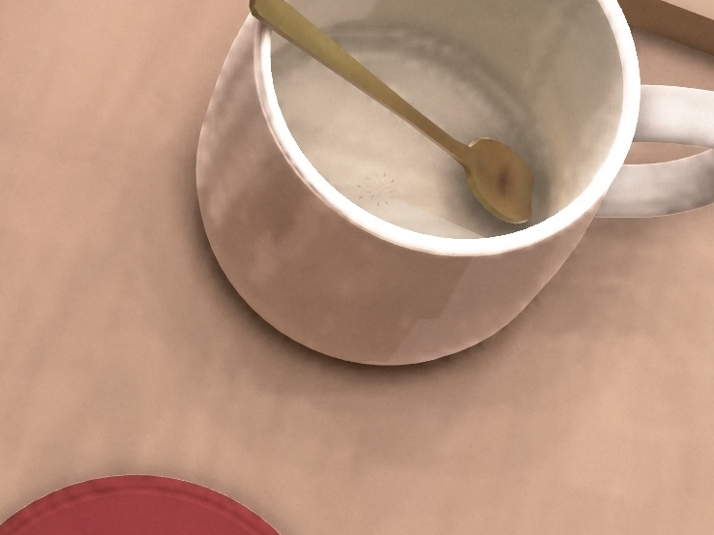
I'd like the distance from the camera to the gold teaspoon @ (509,184). A rough figure will do.
49cm
Give me the range from the camera to the surface at (21,385). A rough figure will do.
47cm
How far is the gold teaspoon @ (509,184) from the surface at (504,2)? A rough figure will do.
5cm
camera to the surface at (463,455) distance pls
A rough figure will do.
48cm
Tell me the distance from the camera to the surface at (631,323). A rough figure will do.
50cm
Looking at this photo, what's the depth of the surface at (517,381)? A rough figure will do.
49cm
What distance separates the surface at (252,481) from the camera? A rough figure will do.
47cm
The surface at (504,2): more than 30cm from the lens or not? True or false?
true
